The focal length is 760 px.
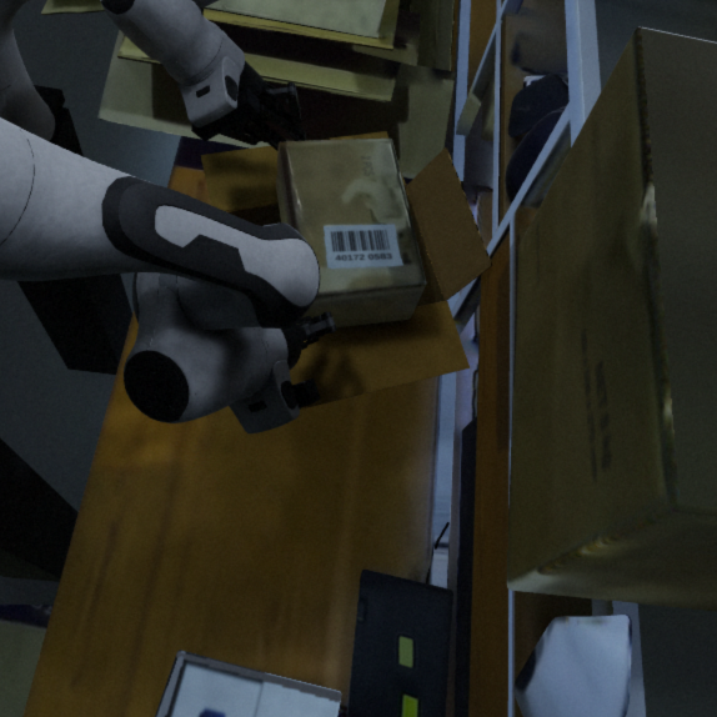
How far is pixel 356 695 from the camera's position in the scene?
1.12 meters

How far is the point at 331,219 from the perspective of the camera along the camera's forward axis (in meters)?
1.03

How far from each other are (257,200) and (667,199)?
0.85m

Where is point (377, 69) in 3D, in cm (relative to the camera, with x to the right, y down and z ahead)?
(3.3, -50.8, 128.3)

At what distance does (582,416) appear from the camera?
45.7cm

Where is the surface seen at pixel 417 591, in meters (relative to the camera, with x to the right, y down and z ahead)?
(0.087, 0.327, 1.147)

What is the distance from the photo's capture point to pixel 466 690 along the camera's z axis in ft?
3.63

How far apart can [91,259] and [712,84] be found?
1.430ft

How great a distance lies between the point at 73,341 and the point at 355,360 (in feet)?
3.37

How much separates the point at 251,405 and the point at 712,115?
572 mm

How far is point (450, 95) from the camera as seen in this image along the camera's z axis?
136.4 centimetres

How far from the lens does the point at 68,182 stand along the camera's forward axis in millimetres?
538

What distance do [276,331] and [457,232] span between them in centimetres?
39.6

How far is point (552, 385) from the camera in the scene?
525mm

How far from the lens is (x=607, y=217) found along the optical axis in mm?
449

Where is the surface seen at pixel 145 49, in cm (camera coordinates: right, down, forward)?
(-25.8, -37.3, 89.6)

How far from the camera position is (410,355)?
1.11m
